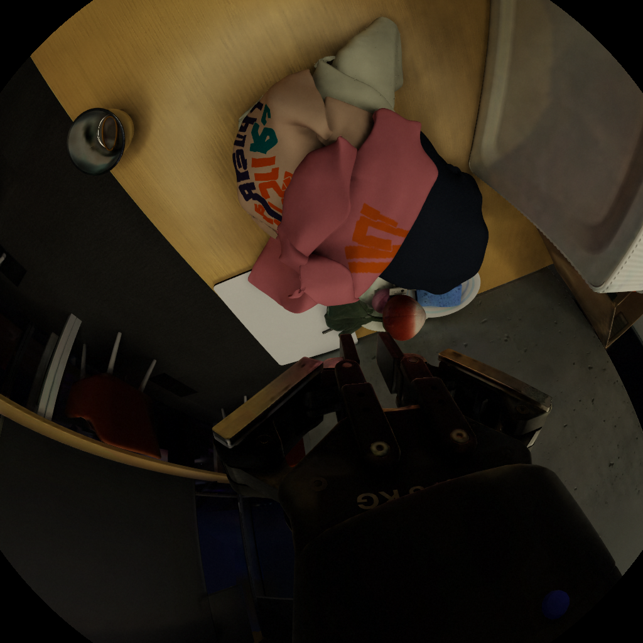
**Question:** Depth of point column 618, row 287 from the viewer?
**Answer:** It's 147 mm away.

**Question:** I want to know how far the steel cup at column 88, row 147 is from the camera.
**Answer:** The steel cup at column 88, row 147 sits about 188 mm away.

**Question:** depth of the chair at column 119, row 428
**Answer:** It's roughly 1119 mm from the lens.

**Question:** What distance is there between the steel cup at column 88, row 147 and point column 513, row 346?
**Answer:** It's about 799 mm.

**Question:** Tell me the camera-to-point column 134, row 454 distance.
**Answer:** The depth is 1371 mm.

